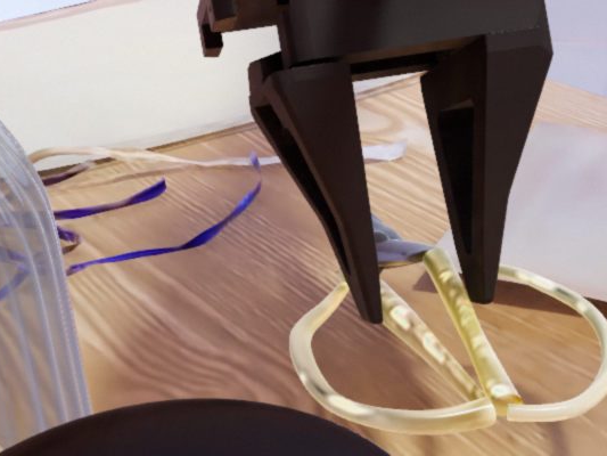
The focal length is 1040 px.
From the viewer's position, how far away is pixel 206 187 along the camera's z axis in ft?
1.612

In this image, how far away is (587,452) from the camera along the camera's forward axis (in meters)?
0.310

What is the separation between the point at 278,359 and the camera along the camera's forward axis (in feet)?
1.193

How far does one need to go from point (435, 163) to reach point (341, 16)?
0.231m

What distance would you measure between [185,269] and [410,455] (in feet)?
0.477

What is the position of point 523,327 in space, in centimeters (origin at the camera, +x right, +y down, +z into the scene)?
(7.8, 3.5, 36.9)

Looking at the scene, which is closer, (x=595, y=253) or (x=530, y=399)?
(x=530, y=399)

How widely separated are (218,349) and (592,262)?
143 mm

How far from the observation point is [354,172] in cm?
28.1

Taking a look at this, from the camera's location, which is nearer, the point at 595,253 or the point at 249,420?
the point at 249,420

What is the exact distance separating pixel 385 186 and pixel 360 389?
6.00 inches

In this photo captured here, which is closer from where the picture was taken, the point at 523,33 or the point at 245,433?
the point at 245,433

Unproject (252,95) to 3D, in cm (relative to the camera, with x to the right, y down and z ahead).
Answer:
(-1.6, -4.1, 31.9)

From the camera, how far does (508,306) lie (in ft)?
1.255

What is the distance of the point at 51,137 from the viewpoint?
540 mm

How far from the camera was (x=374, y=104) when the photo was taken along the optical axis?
1.864 feet

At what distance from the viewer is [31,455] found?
0.568ft

